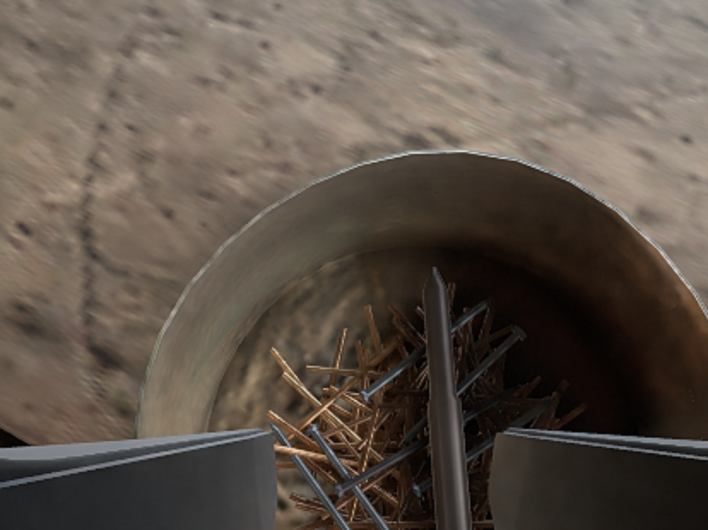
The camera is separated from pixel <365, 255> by 18.8 centimetres.
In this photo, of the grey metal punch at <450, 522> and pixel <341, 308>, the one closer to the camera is the grey metal punch at <450, 522>.
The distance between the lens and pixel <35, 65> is 21.0 centimetres.
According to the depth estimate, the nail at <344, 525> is 15.7 centimetres from the camera.
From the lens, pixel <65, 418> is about 17.6 centimetres away.
